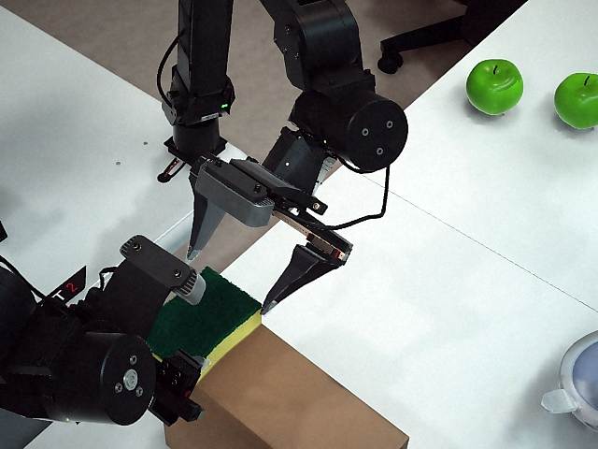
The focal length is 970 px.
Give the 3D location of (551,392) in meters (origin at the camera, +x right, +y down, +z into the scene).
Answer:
(0.262, 0.174, 1.004)

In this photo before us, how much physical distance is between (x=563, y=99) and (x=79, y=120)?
67.7 cm

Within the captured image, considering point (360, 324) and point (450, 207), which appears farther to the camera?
point (450, 207)

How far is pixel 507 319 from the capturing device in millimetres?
1157

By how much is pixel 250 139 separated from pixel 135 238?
1697 mm

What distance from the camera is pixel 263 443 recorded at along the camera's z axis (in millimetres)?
854

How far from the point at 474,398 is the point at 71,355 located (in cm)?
56.9

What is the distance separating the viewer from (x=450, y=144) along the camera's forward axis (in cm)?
135.5

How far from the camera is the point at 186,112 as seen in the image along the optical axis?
1204mm

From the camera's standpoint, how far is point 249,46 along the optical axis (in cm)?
269.5

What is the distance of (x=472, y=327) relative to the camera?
3.764 feet

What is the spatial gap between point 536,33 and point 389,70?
1.10m

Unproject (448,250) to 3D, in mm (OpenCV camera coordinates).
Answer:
(190, 33, 1226)

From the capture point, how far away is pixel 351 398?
34.67 inches

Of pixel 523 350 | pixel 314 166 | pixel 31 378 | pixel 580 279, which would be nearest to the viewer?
pixel 31 378

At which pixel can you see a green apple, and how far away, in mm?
(492, 76), 1360 mm

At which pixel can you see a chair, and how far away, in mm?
(412, 37), 2577 mm

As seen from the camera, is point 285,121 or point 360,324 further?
point 285,121

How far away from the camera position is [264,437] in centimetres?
85.1
